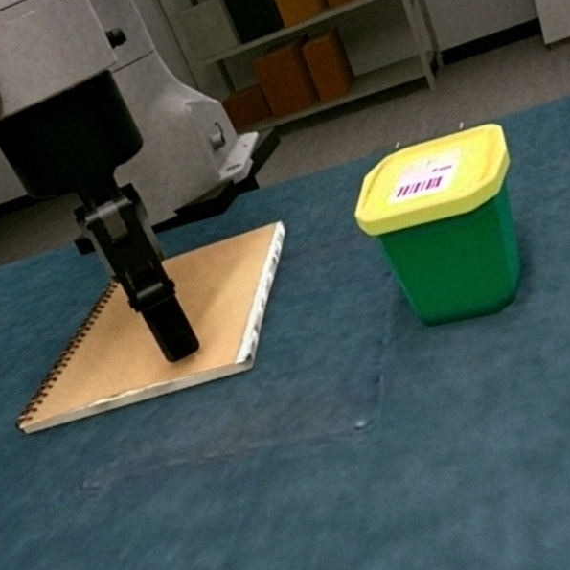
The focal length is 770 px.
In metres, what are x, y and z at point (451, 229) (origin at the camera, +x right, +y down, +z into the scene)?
(0.078, -0.026, 0.362)

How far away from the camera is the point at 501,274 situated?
1.241 ft

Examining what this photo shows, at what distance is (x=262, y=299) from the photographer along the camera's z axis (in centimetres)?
50.3

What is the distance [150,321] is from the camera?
0.447 m

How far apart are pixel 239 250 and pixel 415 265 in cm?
23.8

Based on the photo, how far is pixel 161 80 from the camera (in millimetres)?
740

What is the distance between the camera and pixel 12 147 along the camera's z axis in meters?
0.424

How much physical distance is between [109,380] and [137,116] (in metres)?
0.327

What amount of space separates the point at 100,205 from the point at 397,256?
17.0cm

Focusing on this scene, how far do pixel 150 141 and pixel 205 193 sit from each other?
0.071 metres

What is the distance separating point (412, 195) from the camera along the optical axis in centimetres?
37.0

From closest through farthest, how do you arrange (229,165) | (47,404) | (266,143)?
(47,404) → (229,165) → (266,143)

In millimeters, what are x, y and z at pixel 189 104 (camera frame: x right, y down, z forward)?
(-92, -174, 753)

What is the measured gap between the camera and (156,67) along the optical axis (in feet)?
2.420

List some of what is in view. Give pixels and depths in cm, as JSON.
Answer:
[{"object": "notebook", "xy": [116, 335], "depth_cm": 53.9}]

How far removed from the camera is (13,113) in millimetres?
405

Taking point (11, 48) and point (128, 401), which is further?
point (128, 401)

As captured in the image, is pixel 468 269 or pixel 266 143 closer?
pixel 468 269
